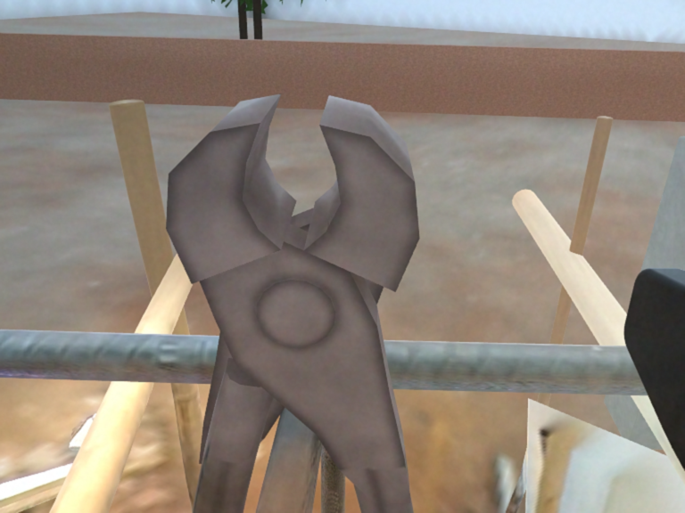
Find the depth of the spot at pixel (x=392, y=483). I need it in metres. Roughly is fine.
Around 0.09 metres.
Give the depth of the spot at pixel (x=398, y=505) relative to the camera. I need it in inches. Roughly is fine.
Around 4 inches.
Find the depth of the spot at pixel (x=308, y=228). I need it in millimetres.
Around 79 millimetres.
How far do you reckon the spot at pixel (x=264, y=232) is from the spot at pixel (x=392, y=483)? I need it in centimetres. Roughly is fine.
Around 5 centimetres.
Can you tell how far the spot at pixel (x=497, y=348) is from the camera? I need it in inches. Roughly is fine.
Around 6 inches.
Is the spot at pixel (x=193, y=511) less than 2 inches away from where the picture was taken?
No.
